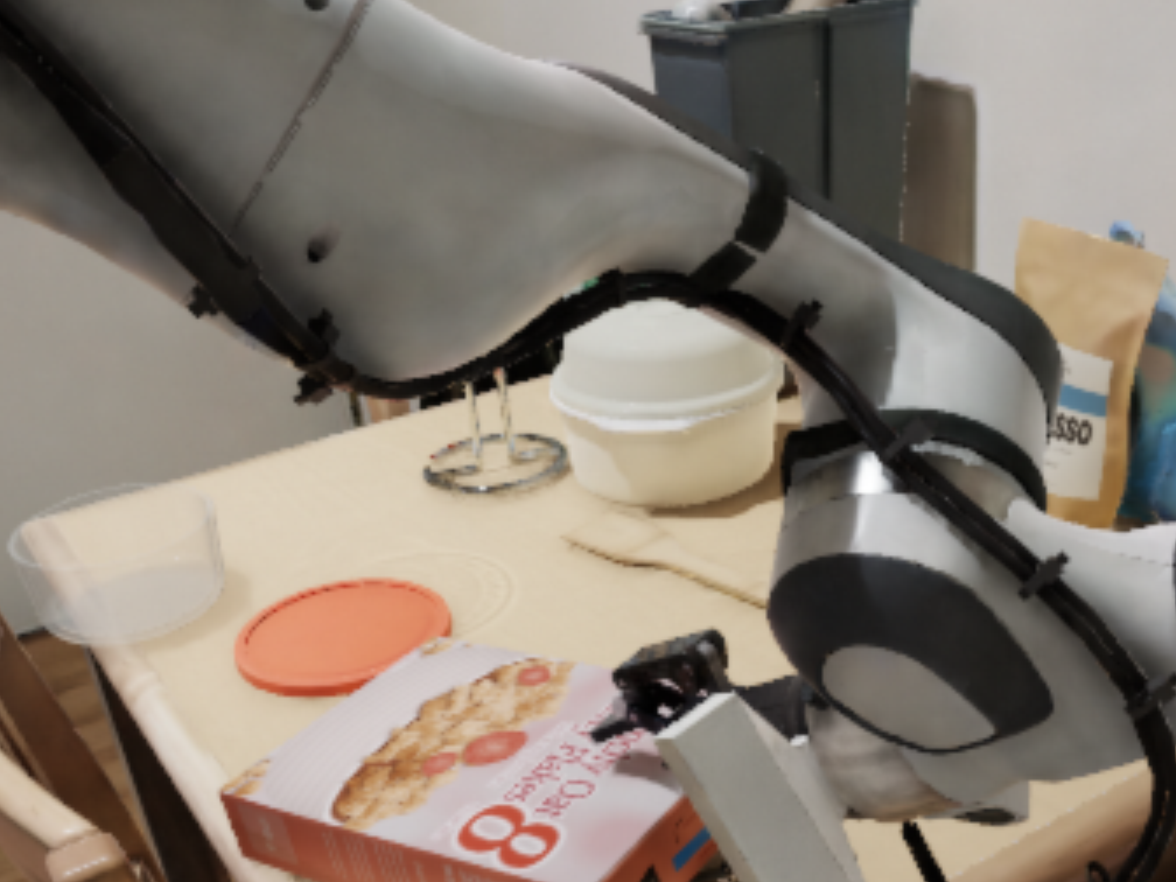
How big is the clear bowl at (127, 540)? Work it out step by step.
Actual span ~ 13.9 cm
Edge pixels: (28, 588), (219, 540)
Apparent span = sqrt((219 - 28)**2 + (588 - 540)**2) = 197 px
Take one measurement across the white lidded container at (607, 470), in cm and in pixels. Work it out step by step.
Actual span ~ 17.6 cm
Edge pixels: (571, 449), (772, 440)
Apparent span = sqrt((772 - 571)**2 + (449 - 440)**2) = 201 px
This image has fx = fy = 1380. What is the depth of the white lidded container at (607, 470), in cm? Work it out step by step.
Depth = focal length * actual span / apparent span = 1380 * 17.6 / 201 = 120.8 cm
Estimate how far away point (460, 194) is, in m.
0.380
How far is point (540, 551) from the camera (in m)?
1.134
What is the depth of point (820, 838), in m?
0.580
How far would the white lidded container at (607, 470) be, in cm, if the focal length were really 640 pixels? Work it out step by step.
Depth = focal length * actual span / apparent span = 640 * 17.6 / 201 = 56.0 cm
